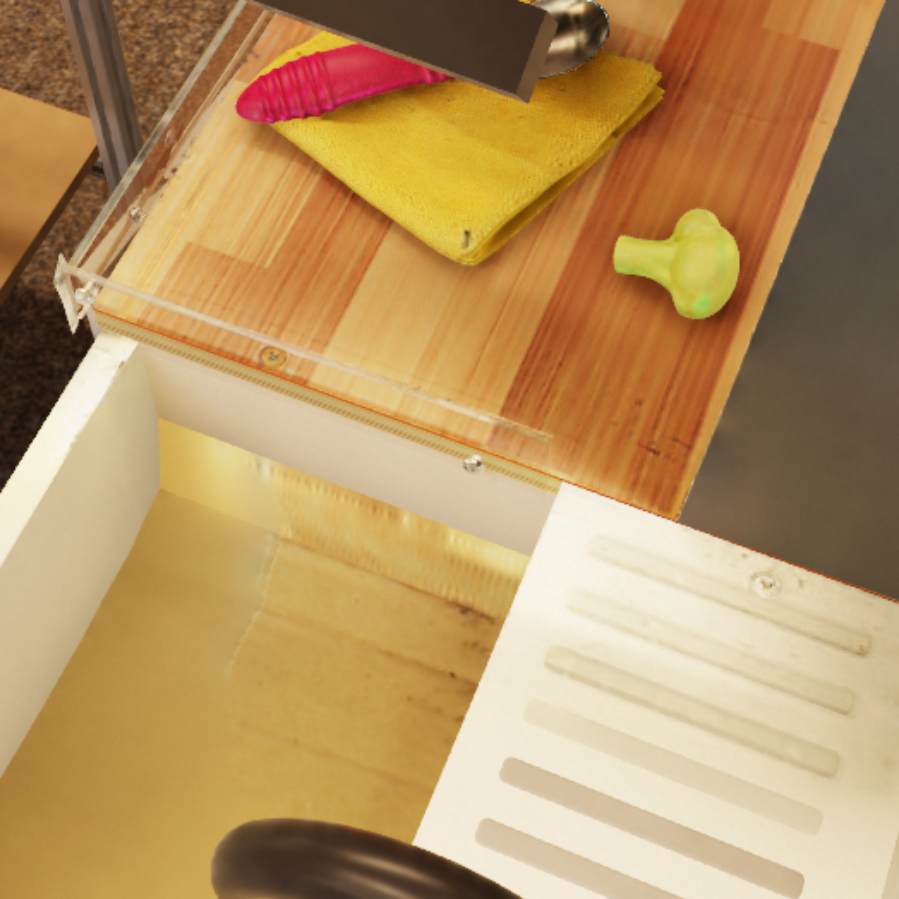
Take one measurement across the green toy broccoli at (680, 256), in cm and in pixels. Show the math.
Actual span: about 2.8 cm
Opposite edges: (662, 285), (711, 212)
Span in the image = sqrt((711 - 662)^2 + (285 - 212)^2) = 88 px
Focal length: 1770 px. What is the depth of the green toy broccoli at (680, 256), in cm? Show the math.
Depth = focal length * actual span / span in the image = 1770 * 2.8 / 88 = 56.3 cm
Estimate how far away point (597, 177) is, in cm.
59.6
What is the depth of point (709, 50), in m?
0.63
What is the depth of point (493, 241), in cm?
57.6
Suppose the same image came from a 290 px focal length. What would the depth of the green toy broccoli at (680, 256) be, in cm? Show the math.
Depth = focal length * actual span / span in the image = 290 * 2.8 / 88 = 9.2 cm
